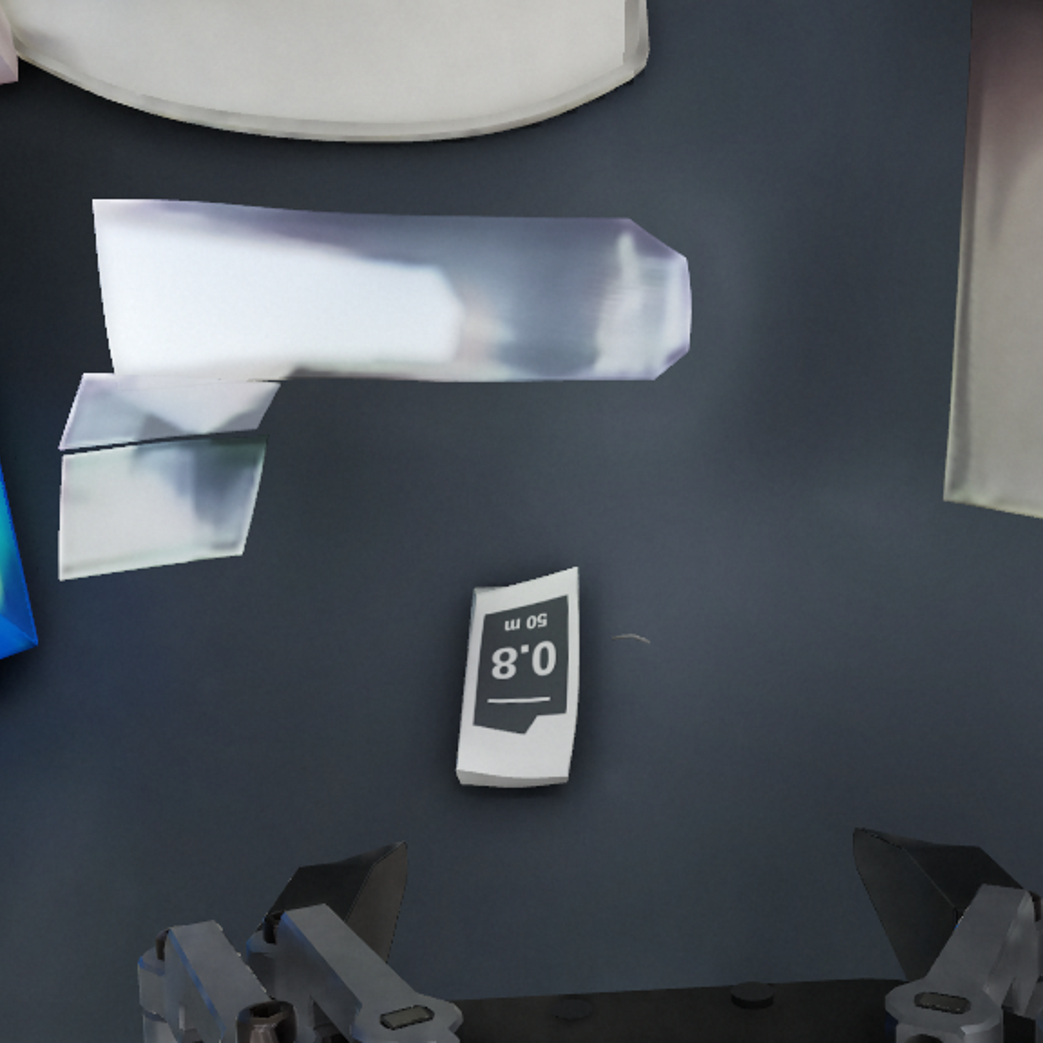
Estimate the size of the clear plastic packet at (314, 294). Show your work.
Real size ≈ 18.9 cm
Endpoints: (101, 286), (691, 309)
Size in the image = sqrt((691 - 101)^2 + (309 - 286)^2) = 590 px
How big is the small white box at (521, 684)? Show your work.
Real size ≈ 5.6 cm
Endpoints: (512, 787), (532, 579)
Size in the image = sqrt((532 - 512)^2 + (787 - 579)^2) = 209 px
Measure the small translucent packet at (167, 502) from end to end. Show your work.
Real size ≈ 5.8 cm
Endpoints: (60, 518), (258, 489)
Size in the image = sqrt((258 - 60)^2 + (518 - 489)^2) = 200 px
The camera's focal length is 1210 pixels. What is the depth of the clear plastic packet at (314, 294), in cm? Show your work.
Distance from the camera = focal length * real size / size in the image = 1210 * 18.9 / 590 = 38.8 cm
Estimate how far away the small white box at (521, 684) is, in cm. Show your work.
Distance from the camera = focal length * real size / size in the image = 1210 * 5.6 / 209 = 32.4 cm
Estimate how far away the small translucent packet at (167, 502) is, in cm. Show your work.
Distance from the camera = focal length * real size / size in the image = 1210 * 5.8 / 200 = 35.1 cm
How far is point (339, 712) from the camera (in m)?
0.33
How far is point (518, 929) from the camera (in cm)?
30.1
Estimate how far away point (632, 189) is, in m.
0.40
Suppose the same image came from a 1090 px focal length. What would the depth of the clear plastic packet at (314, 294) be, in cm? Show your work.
Distance from the camera = focal length * real size / size in the image = 1090 * 18.9 / 590 = 34.9 cm
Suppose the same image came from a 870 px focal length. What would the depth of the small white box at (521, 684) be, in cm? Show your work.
Distance from the camera = focal length * real size / size in the image = 870 * 5.6 / 209 = 23.3 cm
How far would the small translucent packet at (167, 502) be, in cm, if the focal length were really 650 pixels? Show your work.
Distance from the camera = focal length * real size / size in the image = 650 * 5.8 / 200 = 18.9 cm
